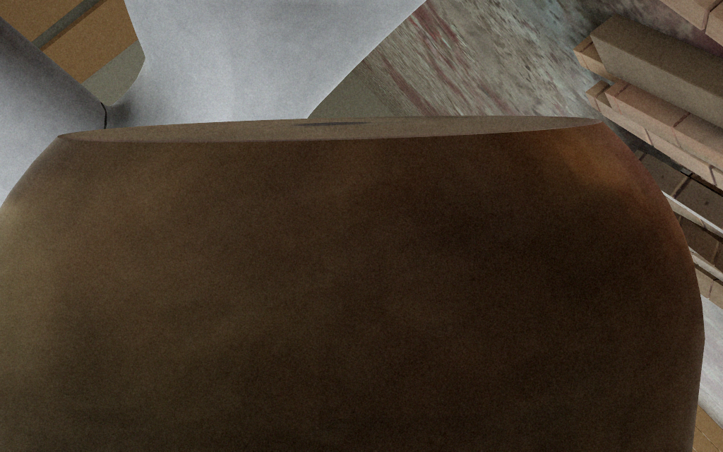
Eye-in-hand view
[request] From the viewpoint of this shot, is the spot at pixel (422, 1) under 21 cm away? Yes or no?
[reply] No.
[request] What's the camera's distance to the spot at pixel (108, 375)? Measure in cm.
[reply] 4
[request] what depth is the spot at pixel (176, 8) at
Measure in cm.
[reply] 24
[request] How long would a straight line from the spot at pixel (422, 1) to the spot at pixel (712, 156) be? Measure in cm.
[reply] 29
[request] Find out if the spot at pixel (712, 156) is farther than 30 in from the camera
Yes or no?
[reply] No.
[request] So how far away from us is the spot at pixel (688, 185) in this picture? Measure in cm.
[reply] 57
